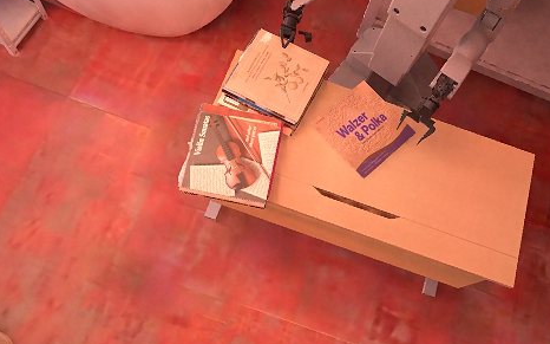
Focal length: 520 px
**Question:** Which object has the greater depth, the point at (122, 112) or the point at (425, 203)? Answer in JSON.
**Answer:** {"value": "point at (122, 112)"}

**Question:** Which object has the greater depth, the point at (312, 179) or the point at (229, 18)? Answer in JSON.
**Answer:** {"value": "point at (229, 18)"}

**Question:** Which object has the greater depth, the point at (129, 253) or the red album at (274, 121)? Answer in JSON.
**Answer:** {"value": "point at (129, 253)"}

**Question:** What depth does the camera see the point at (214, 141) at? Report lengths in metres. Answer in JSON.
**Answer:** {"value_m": 1.96}

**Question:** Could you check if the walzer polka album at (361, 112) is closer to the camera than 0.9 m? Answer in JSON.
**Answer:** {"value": false}

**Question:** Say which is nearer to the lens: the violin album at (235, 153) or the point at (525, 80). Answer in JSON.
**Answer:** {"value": "violin album at (235, 153)"}

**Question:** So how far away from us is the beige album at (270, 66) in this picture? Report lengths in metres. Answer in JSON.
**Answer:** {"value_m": 2.08}

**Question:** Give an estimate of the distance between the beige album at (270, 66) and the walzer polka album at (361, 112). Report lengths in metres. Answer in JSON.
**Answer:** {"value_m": 0.42}

